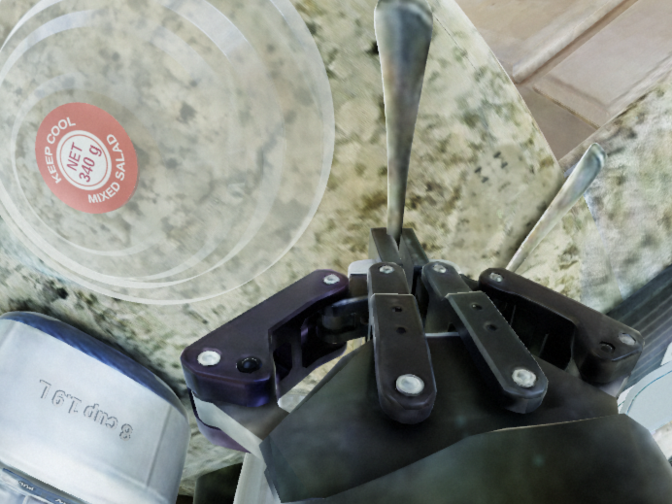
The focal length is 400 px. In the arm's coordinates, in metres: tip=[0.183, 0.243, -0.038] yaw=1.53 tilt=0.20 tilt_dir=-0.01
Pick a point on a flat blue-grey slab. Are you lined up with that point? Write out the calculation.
Flat blue-grey slab: pixel (660, 391)
Spot straight below the gripper: (377, 202)
Error right in the picture ≈ 0.344 m
Error up in the picture ≈ -0.203 m
Picture right, in the arm's axes = (cos(yaw), sin(yaw)) = (cos(1.53), sin(1.53)) = (0.041, 0.999)
Picture up, in the arm's axes = (-sin(yaw), cos(yaw)) = (-0.999, 0.041)
Move = error right * picture right + error up * picture up = 0.344 * (0.041, 0.999) + (-0.203) * (-0.999, 0.041) = (0.217, 0.335) m
Target = tip + move = (0.183, 0.243) + (0.217, 0.335) = (0.400, 0.578) m
Length of the move = sqrt(0.217^2 + 0.335^2) = 0.399 m
Lined up (within 0.02 m)? 0.399 >= 0.02, so no
